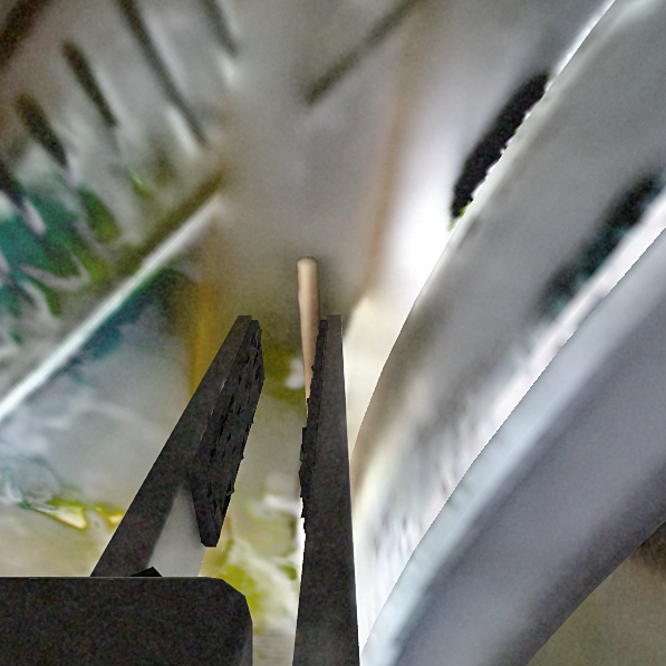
sensor-to-spot at pixel (374, 508) distance (millimeters)	125
sensor-to-spot at pixel (584, 103) distance (millimeters)	73
sensor-to-spot at pixel (606, 28) distance (millimeters)	73
